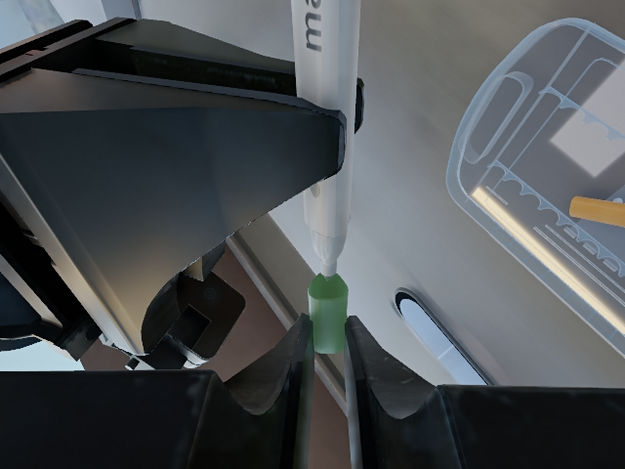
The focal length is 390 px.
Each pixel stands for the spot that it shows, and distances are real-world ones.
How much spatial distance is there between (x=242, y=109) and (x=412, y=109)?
273mm

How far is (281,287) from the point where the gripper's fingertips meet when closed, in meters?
0.30

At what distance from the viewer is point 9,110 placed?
0.08m

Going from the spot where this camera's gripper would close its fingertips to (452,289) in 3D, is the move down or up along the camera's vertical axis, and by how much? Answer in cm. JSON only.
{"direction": "down", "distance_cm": 2.6}

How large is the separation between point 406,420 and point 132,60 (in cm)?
11.2

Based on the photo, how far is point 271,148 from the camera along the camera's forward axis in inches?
3.19

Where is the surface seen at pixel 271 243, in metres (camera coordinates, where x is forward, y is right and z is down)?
(0.461, -0.048, 0.011)

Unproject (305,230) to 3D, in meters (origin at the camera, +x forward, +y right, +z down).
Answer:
(0.593, -0.011, -0.007)

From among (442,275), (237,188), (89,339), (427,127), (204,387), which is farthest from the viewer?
(442,275)

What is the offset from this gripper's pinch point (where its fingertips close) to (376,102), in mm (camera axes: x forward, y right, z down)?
(210, 52, -146)

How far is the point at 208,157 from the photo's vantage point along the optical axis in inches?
3.38

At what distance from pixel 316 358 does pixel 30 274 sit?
30.5 cm

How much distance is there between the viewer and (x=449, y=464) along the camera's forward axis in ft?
0.10

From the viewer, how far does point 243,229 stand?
0.47 metres

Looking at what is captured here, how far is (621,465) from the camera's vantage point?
0.085 feet

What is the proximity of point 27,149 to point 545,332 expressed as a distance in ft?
1.15

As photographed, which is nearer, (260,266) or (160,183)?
(160,183)

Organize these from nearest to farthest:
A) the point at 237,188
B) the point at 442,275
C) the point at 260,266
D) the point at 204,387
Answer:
1. the point at 204,387
2. the point at 237,188
3. the point at 442,275
4. the point at 260,266

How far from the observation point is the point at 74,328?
0.463 feet

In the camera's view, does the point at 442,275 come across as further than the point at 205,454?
Yes

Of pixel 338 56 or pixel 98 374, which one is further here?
pixel 338 56

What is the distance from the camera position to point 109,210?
0.10m

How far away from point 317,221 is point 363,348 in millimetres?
35

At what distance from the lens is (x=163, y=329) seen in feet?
0.50

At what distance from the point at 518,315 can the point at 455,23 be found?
0.756 feet

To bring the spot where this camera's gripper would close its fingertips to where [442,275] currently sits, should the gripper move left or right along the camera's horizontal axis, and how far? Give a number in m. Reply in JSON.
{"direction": "right", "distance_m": 0.122}

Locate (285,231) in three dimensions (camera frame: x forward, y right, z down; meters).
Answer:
(0.658, -0.045, -0.006)
